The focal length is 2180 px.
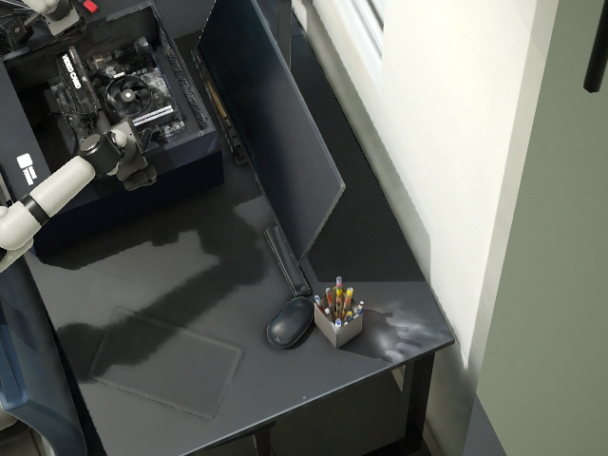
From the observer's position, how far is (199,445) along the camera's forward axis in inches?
170.76

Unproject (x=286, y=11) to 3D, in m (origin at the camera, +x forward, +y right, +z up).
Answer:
(4.495, -0.036, 0.446)

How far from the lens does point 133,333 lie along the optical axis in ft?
14.535

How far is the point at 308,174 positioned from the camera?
427.3 centimetres

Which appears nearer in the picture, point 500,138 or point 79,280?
point 500,138

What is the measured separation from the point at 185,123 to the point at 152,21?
0.742 ft

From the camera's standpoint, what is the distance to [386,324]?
444.0 cm

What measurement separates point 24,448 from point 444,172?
161.4 centimetres

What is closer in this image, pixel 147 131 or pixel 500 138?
pixel 500 138

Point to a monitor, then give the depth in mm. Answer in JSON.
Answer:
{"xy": [258, 67], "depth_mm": 4360}

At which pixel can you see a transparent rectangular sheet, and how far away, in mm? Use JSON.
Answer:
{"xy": [203, 371], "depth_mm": 4397}

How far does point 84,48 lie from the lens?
4584 millimetres

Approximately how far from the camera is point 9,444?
203.92 inches

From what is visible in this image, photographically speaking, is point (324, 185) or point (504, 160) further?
point (324, 185)

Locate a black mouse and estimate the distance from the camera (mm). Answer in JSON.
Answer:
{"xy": [295, 313], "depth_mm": 4413}

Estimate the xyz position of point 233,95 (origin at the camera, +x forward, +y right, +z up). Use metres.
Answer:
(4.501, -0.146, 0.274)

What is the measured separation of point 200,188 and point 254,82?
0.268 meters

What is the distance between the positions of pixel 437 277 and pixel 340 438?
35.19 inches

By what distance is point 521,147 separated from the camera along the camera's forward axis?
345.5 centimetres

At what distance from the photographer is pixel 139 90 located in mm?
4579
